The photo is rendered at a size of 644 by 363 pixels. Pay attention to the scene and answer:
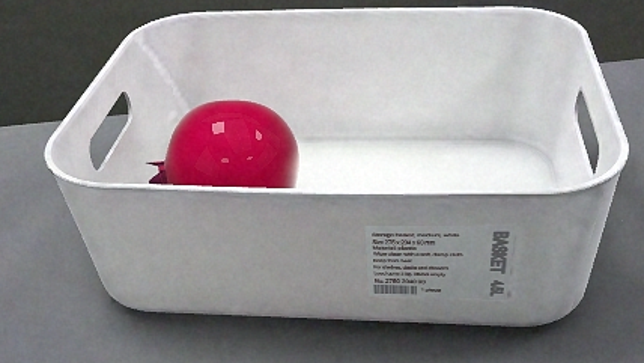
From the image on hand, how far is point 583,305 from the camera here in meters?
0.41

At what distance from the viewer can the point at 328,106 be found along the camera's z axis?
545mm

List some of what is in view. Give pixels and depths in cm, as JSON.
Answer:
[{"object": "white plastic basket", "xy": [470, 214], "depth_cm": 34.9}]

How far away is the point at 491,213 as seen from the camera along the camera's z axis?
0.35m

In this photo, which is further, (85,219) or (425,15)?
(425,15)

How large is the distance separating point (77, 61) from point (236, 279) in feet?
1.55

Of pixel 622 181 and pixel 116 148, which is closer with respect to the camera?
pixel 116 148

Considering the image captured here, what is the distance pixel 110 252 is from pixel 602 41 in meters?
0.62

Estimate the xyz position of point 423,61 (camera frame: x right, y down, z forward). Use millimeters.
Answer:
(66, -78, 523)

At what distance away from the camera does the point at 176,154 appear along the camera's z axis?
44.6 cm

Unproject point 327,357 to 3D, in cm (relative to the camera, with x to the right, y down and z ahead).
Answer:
(0.2, 8.6, 39.2)

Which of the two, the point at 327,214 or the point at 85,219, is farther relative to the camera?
the point at 85,219

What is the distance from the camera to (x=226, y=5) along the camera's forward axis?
0.78m

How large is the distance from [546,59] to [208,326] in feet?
0.87

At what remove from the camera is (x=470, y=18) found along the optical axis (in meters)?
0.51

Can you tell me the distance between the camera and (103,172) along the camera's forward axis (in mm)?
451

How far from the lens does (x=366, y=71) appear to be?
531 mm

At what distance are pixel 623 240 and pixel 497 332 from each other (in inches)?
4.22
